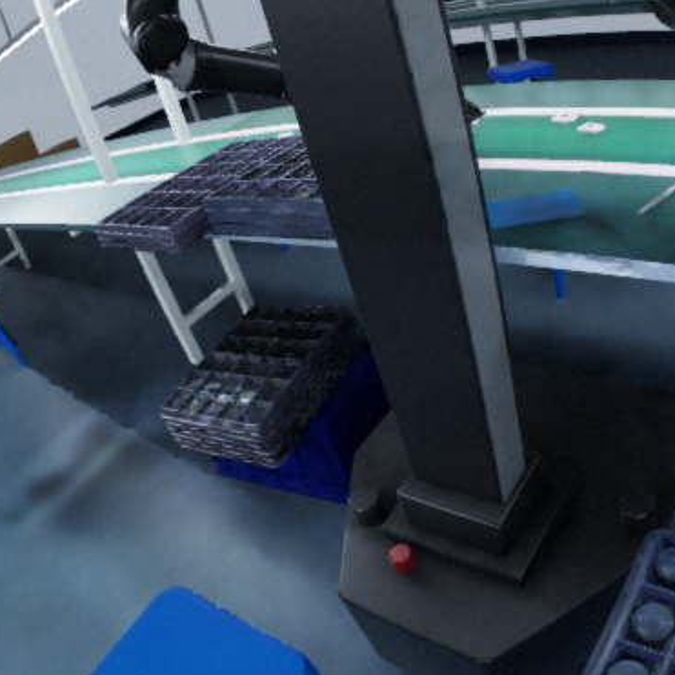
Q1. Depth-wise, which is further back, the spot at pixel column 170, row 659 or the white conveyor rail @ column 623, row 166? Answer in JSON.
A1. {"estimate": "white conveyor rail @ column 623, row 166"}

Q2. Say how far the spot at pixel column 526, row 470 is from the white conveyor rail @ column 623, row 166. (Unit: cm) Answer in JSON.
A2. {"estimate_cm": 47}

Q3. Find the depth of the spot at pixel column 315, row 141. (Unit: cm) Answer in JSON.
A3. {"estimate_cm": 57}

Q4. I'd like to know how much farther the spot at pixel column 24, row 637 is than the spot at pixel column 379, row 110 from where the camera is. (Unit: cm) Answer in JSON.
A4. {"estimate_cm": 77}

